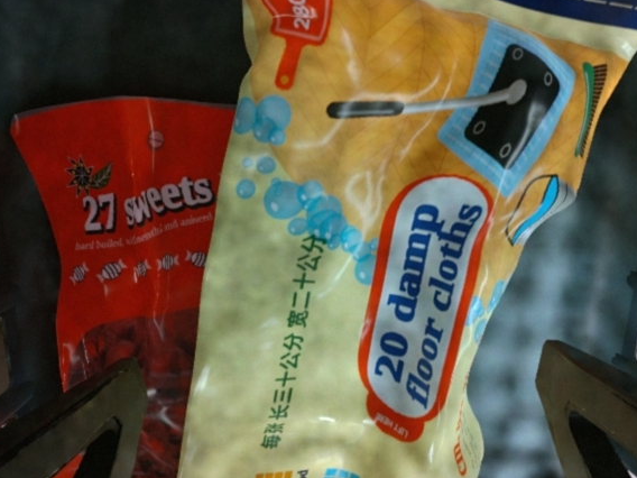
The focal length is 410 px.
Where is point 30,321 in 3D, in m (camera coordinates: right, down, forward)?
(-0.100, 0.029, 0.145)

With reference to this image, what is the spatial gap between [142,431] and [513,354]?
0.15 m

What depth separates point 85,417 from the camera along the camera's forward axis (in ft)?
0.24

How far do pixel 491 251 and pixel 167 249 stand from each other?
10.2 cm

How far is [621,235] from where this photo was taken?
16.2cm

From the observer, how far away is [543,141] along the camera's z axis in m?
0.12

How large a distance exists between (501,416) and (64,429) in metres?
0.18

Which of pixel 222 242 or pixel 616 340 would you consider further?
pixel 616 340

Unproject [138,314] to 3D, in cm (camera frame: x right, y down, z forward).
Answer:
(-5.9, 2.5, 13.5)

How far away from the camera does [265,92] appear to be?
103 mm

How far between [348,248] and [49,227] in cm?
10.5

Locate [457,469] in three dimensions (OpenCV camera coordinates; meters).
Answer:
(0.046, 0.076, 0.135)

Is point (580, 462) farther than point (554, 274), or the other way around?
point (554, 274)

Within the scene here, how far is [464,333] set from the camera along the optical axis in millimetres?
125

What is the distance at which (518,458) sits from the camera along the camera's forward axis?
19.2cm

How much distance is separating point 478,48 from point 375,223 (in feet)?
0.19

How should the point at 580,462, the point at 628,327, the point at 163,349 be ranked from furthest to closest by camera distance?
1. the point at 628,327
2. the point at 163,349
3. the point at 580,462

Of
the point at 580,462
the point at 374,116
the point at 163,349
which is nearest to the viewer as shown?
the point at 580,462

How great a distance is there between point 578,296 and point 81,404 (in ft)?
0.60

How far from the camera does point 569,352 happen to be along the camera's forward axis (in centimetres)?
8.3

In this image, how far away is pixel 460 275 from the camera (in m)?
0.12

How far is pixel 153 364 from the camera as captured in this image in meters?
0.14

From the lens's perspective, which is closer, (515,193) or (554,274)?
(515,193)
